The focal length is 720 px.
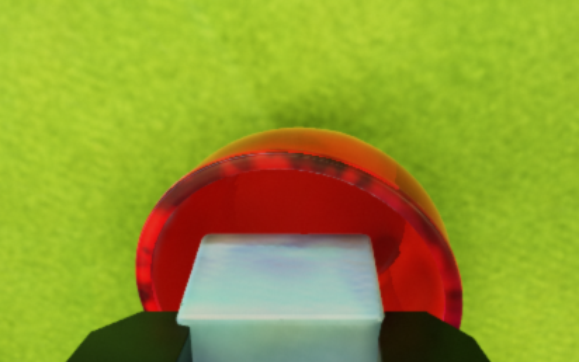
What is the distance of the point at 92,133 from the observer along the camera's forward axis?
0.126 m

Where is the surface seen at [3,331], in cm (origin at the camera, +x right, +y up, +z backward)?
(-5.6, -3.0, -14.2)

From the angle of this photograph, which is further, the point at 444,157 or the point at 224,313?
the point at 444,157

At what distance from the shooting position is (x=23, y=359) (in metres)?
0.145

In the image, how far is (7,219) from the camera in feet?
0.437

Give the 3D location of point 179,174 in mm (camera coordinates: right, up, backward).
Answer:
(-20, 1, -128)

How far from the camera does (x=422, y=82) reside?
0.120 metres

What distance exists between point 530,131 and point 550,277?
29mm

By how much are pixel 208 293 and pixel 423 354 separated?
1.08 inches

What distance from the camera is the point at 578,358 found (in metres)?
0.139

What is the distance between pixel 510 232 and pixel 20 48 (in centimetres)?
9.1

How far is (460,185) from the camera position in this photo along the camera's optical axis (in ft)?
0.416

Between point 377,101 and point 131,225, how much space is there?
0.050 meters

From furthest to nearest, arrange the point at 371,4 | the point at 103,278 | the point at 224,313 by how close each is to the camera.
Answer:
the point at 103,278, the point at 371,4, the point at 224,313

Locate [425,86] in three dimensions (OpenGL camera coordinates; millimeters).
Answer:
(23, 16, -121)

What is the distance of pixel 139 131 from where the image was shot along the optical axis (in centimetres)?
12.6

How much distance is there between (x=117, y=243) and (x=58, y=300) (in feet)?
0.059

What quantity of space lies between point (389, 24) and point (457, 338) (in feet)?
0.189

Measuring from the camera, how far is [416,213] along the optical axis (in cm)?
9.1

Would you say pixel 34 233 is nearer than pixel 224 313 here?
No

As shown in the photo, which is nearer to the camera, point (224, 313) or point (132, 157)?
point (224, 313)

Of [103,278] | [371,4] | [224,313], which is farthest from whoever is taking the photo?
[103,278]

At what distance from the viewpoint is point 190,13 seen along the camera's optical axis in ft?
0.387
